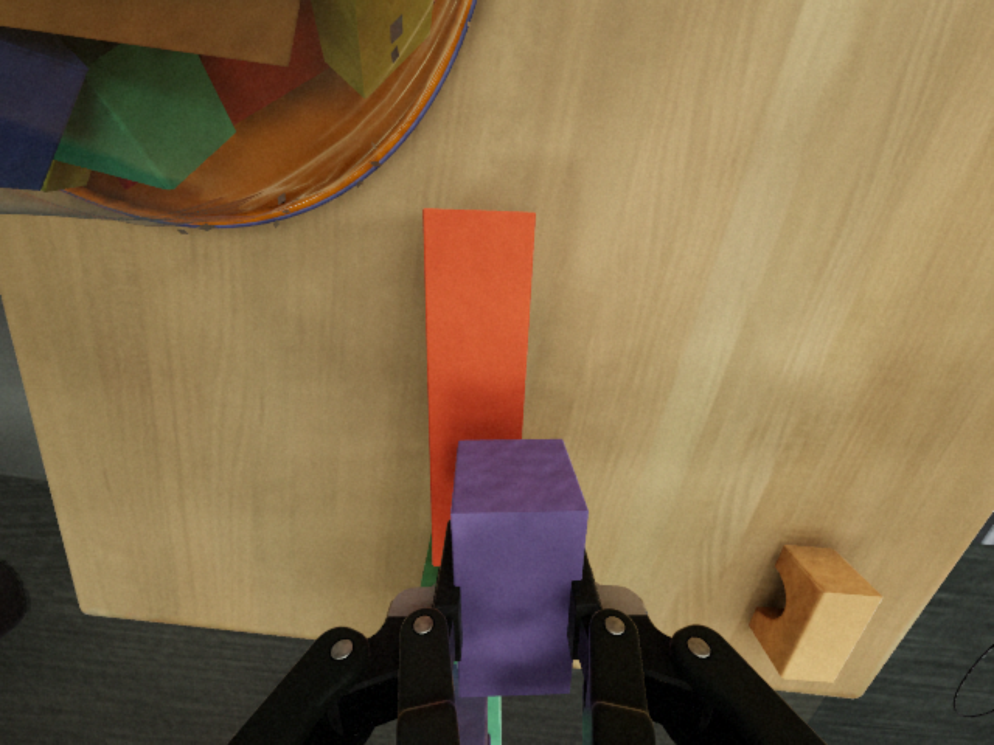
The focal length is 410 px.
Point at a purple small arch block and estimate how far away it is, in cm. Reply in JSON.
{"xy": [536, 503], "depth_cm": 11.2}
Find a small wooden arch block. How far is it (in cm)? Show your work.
Pixel: (816, 592)
Edges: (776, 669), (841, 557)
Size in the image = √((841 - 776)² + (669 - 557)²) = 129 px
True size ≈ 8.4 cm
Distance = focal length × true size / size in the image = 410 × 8.4 / 129 = 26.7 cm
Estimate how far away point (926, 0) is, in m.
0.17
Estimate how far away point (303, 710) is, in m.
0.09
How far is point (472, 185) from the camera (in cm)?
19.7
